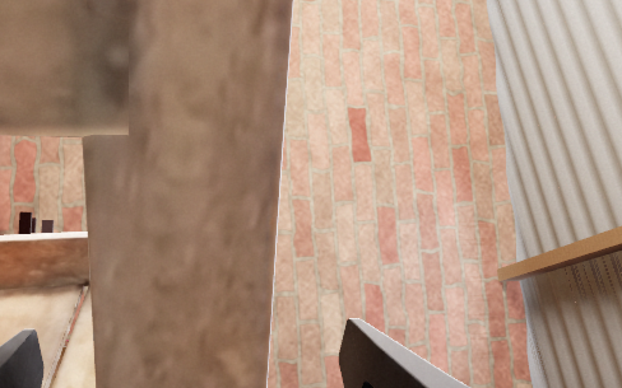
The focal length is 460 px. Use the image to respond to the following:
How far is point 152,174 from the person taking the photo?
7.9 centimetres

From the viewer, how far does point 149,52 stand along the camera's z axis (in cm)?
7.5

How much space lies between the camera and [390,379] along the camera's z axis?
9.0 cm

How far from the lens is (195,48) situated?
7.7cm

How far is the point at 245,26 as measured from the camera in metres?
0.079

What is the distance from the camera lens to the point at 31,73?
0.227ft

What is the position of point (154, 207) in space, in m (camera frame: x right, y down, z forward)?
(-0.030, 0.003, 0.080)

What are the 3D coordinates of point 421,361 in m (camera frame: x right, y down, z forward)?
(0.019, 0.032, 0.090)

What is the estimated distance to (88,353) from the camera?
0.231 metres

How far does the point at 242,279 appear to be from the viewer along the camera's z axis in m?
0.089

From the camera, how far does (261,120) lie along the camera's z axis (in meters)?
0.083

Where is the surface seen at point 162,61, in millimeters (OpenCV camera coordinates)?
(-26, -22, 76)
